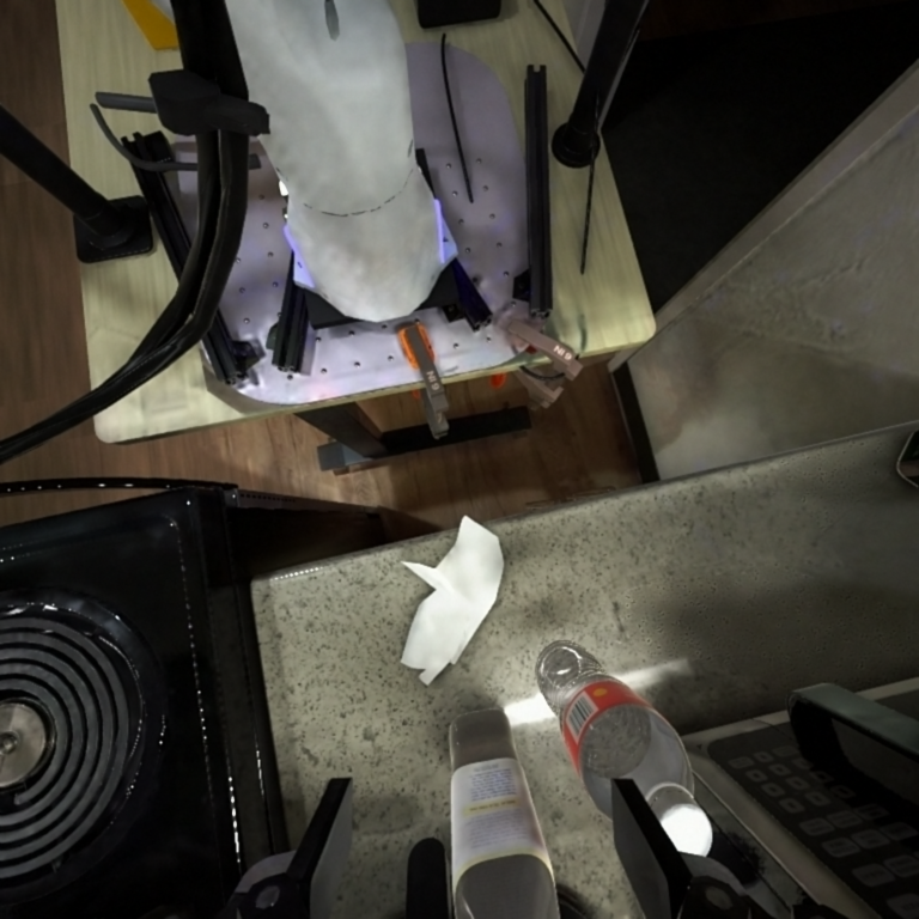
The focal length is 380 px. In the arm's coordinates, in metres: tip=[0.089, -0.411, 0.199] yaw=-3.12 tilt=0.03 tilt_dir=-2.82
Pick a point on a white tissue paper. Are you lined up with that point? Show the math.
White tissue paper: pixel (445, 634)
Going straight down, the gripper lands at: (459, 614)
Gap right in the picture ≈ -0.013 m
Gap up in the picture ≈ -0.017 m
Picture right, in the arm's axes = (cos(yaw), sin(yaw)) = (cos(-3.12), sin(-3.12)) = (-1.000, -0.022)
Picture up, in the arm's axes = (-sin(yaw), cos(yaw)) = (0.022, -1.000)
Move = gap right × picture right + gap up × picture up = -0.013 × (-1.000, -0.022) + (-0.017) × (0.022, -1.000) = (0.013, 0.017) m
Target = tip + move = (0.089, -0.411) + (0.013, 0.017) = (0.102, -0.394) m
Distance to move = √(0.013² + 0.017²) = 0.021 m
Lined up (within 0.02 m)? 0.021 ≥ 0.02, so no
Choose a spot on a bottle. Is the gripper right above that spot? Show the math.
Bottle: pixel (495, 821)
Going straight down, the gripper lands at: (459, 614)
Gap right in the picture ≈ 0.018 m
Gap up in the picture ≈ -0.090 m
Picture right, in the arm's axes = (cos(yaw), sin(yaw)) = (cos(-3.12), sin(-3.12)) = (-1.000, -0.022)
Picture up, in the arm's axes = (-sin(yaw), cos(yaw)) = (0.022, -1.000)
Move = gap right × picture right + gap up × picture up = 0.018 × (-1.000, -0.022) + (-0.090) × (0.022, -1.000) = (-0.020, 0.090) m
Target = tip + move = (0.089, -0.411) + (-0.020, 0.090) = (0.069, -0.321) m
Distance to move = √((-0.020)² + 0.090²) = 0.092 m
Lined up (within 0.02 m)? 0.092 ≥ 0.02, so no
